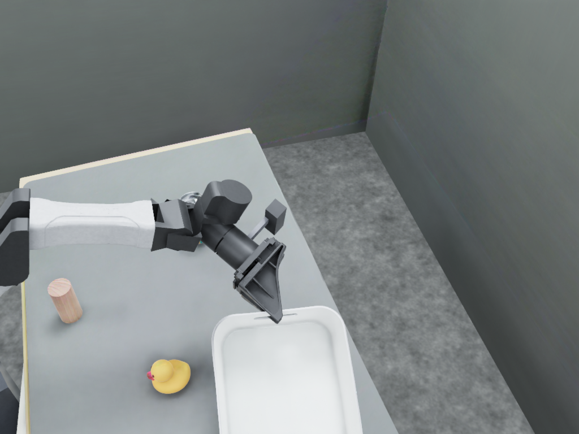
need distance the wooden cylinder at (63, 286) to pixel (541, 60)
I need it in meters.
1.2 metres

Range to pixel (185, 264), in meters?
1.3 metres

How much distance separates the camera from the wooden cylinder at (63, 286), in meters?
1.1 metres

